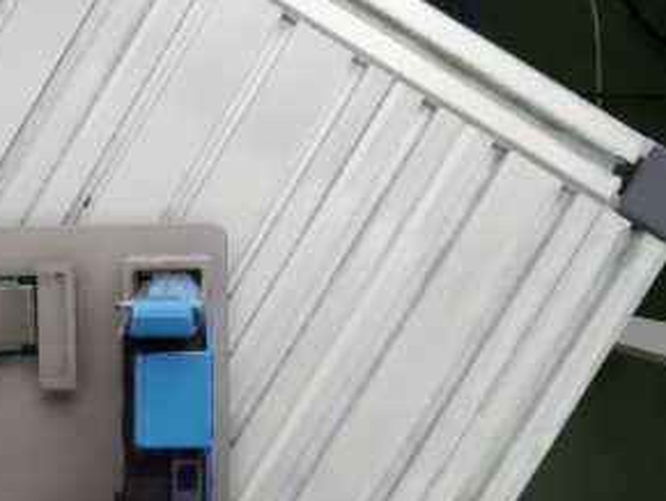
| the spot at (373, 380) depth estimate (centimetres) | 37.5 |
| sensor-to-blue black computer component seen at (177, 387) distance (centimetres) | 19.9 |
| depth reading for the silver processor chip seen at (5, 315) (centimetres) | 31.7 |
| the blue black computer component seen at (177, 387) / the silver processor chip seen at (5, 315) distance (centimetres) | 15.9 |
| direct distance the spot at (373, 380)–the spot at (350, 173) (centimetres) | 10.2 |
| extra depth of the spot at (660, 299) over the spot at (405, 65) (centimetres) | 92.9 |
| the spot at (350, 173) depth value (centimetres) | 36.7 |
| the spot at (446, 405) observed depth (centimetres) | 38.4 |
